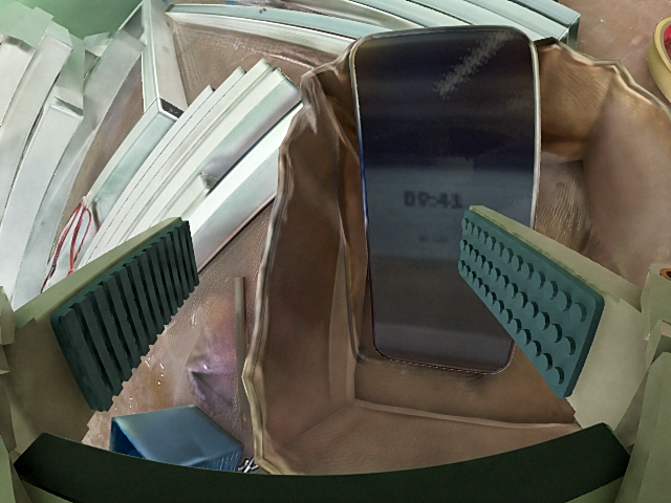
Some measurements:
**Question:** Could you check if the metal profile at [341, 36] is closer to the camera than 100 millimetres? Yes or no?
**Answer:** no

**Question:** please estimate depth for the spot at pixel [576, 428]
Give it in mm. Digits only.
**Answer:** 130

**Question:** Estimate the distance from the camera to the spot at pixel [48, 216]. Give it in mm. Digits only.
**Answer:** 407

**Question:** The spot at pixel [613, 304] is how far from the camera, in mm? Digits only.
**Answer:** 36

